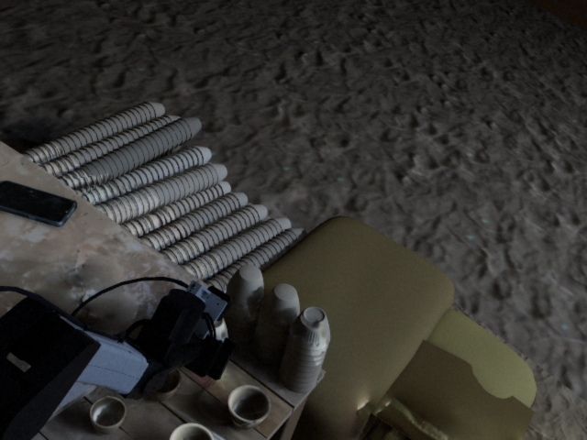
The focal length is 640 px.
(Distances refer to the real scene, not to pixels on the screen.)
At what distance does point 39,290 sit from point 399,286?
0.919 m

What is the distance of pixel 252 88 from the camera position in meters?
2.887

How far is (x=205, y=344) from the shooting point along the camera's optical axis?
93.7cm

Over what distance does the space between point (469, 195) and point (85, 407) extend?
6.392 ft

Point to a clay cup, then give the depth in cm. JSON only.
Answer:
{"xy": [307, 330], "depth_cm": 104.2}

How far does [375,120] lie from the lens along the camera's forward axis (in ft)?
9.551

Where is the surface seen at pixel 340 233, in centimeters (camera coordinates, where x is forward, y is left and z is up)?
(181.5, -13.4, -3.8)

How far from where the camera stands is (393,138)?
9.258 ft

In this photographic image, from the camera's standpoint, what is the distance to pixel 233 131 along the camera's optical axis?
2588 mm

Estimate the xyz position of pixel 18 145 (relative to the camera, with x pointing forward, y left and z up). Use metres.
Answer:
(2.229, 0.956, 0.260)

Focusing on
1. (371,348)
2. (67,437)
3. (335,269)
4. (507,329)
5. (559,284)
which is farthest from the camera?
(559,284)

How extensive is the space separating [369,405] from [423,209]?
46.81 inches

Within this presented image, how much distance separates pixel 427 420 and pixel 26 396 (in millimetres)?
1053

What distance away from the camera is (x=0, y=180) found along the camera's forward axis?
1349mm

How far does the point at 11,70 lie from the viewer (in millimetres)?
2572

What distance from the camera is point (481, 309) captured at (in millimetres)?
2114

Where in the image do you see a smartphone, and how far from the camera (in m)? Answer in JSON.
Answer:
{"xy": [43, 209], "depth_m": 1.294}

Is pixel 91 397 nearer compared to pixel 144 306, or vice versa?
pixel 91 397

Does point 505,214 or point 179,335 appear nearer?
point 179,335
